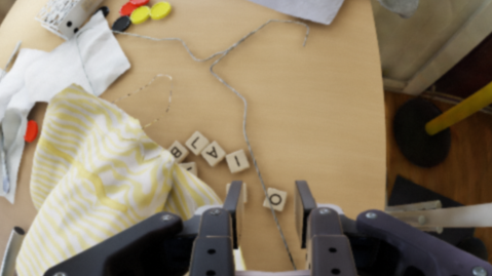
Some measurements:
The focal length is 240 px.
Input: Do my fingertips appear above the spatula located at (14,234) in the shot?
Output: Yes
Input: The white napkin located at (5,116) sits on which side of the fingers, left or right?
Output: Left
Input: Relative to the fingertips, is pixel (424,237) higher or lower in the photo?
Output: Lower
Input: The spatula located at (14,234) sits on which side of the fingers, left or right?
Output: Left
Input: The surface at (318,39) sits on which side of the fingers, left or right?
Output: Right
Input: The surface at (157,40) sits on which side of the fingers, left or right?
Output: Left
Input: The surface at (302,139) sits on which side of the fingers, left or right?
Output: Right
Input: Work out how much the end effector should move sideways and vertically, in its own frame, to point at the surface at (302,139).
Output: Right 3.5 centimeters, then up 1.1 centimeters
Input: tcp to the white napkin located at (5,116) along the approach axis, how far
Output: Approximately 9.4 centimeters
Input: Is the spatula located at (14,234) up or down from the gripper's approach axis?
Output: Down
